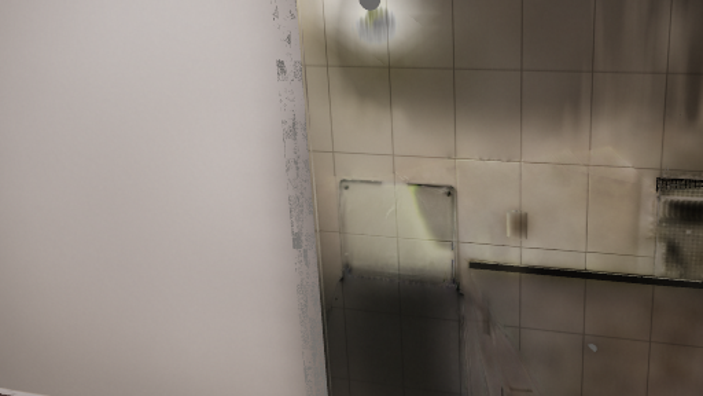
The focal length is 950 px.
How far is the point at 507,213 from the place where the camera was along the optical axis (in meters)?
3.786

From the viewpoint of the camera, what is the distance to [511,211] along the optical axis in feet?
12.386
